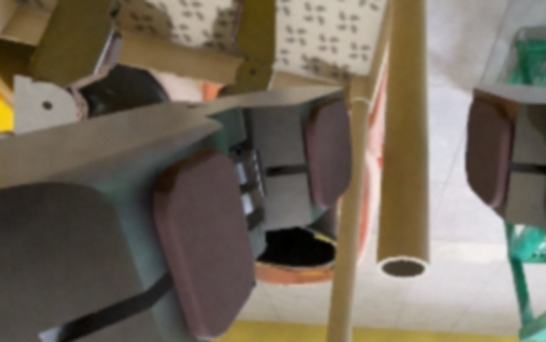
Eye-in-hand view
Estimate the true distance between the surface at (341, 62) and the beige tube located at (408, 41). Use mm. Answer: approximately 236 millimeters
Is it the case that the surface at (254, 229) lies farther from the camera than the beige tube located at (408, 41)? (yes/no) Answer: no
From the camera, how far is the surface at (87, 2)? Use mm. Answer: approximately 327 millimeters
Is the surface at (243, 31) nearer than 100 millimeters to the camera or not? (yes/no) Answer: no
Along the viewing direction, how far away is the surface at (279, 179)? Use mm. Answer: approximately 114 millimeters
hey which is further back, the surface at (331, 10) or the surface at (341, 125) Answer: the surface at (331, 10)
